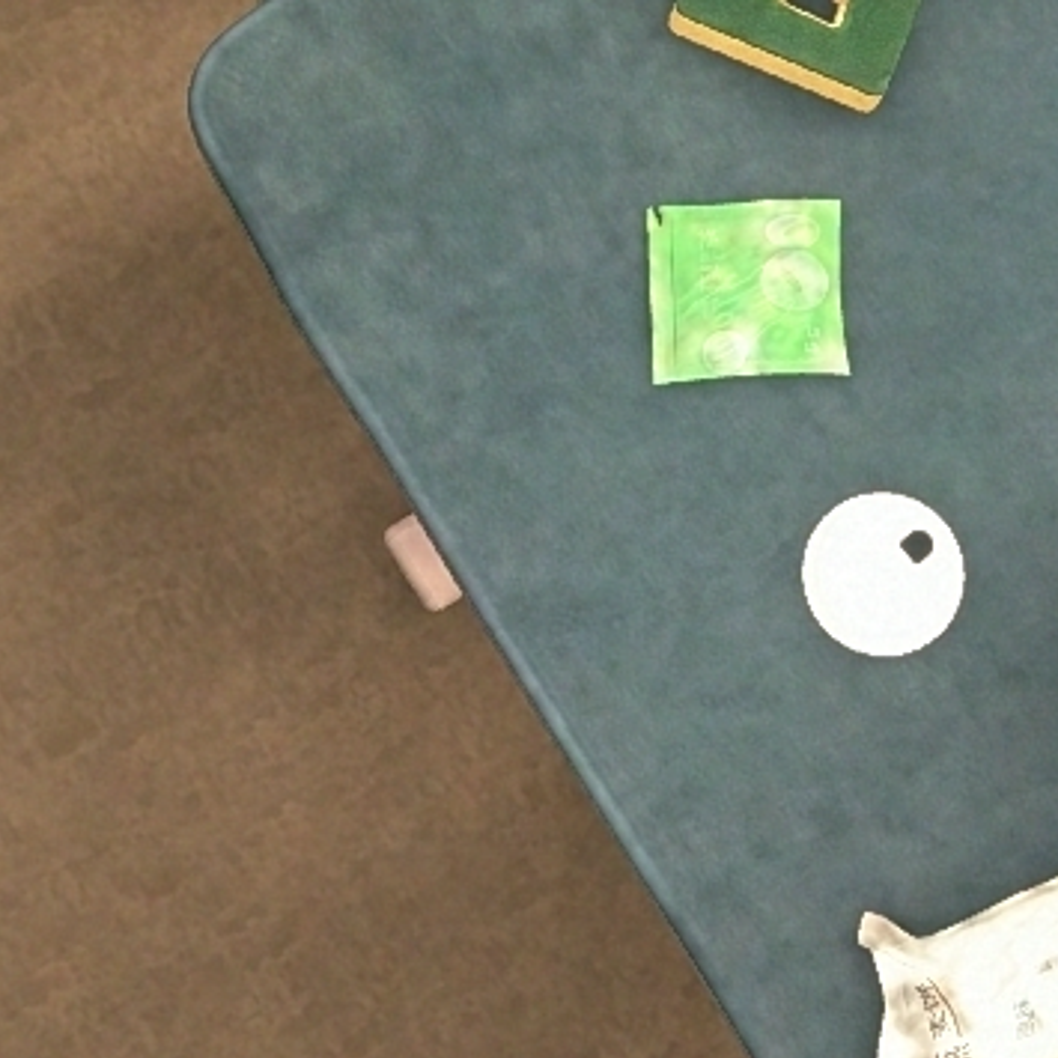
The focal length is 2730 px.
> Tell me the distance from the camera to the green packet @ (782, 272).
Roughly 4.4 ft.
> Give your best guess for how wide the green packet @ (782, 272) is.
Roughly 0.3 ft.
